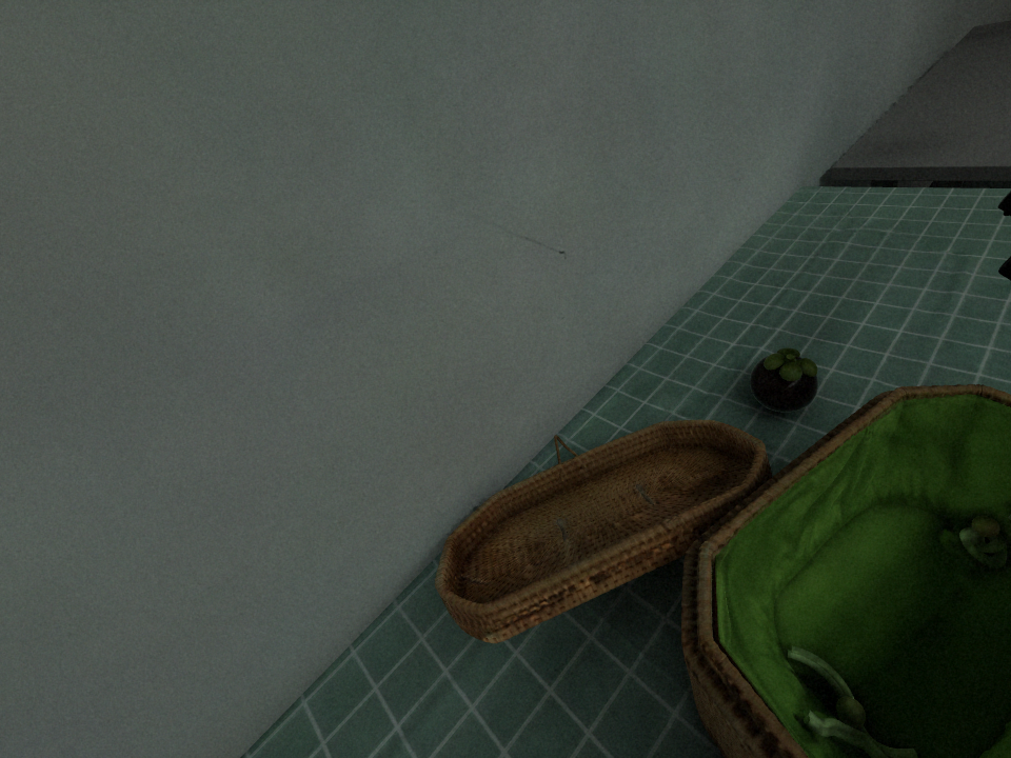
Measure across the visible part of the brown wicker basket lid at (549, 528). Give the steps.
Actual span ≈ 27.7 cm
Endpoints: (435, 582), (748, 434)
Span in pixels = √((748 - 435)² + (582 - 434)²) = 346 px
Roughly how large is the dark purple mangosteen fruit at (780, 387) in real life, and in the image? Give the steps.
Actual span ≈ 6.0 cm
Endpoints: (766, 407), (801, 358)
Span in pixels = √((801 - 766)² + (407 - 358)²) = 60 px
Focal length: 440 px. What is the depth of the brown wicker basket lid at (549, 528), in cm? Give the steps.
Distance = focal length × actual span / span in pixels = 440 × 27.7 / 346 = 35.2 cm
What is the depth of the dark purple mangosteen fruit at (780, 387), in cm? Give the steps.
Distance = focal length × actual span / span in pixels = 440 × 6.0 / 60 = 44.0 cm
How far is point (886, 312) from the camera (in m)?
0.53
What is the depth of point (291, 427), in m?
0.30
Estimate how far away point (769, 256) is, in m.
0.70
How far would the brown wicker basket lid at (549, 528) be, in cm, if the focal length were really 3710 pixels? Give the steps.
Distance = focal length × actual span / span in pixels = 3710 × 27.7 / 346 = 297.0 cm
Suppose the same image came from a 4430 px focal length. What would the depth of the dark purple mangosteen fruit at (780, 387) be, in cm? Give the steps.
Distance = focal length × actual span / span in pixels = 4430 × 6.0 / 60 = 443.0 cm
